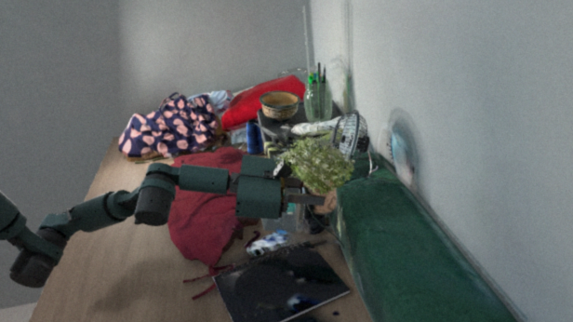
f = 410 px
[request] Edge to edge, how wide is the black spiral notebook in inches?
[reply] 9.2 inches
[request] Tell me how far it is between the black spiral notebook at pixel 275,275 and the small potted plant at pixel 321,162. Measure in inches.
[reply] 11.8 inches
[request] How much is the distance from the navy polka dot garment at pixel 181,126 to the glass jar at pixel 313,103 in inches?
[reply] 19.8 inches
